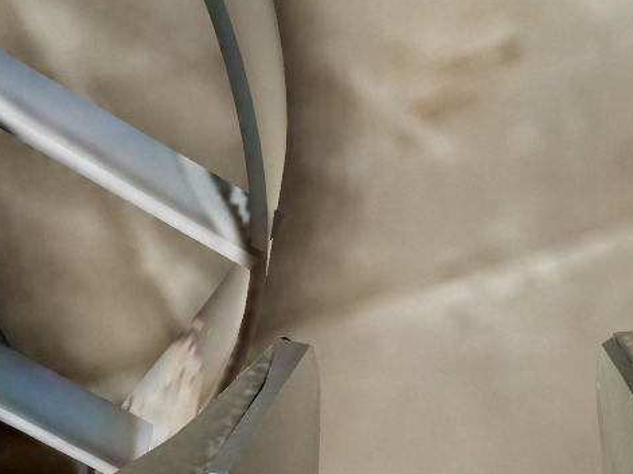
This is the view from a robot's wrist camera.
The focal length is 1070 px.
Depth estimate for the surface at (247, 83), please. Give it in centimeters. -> 16.2 centimeters
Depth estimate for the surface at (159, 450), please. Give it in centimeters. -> 10.7 centimeters
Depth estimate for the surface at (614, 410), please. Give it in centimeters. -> 12.9 centimeters
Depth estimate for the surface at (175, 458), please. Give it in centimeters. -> 10.4 centimeters
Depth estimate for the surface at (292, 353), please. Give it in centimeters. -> 13.8 centimeters
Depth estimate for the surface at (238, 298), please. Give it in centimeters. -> 19.5 centimeters
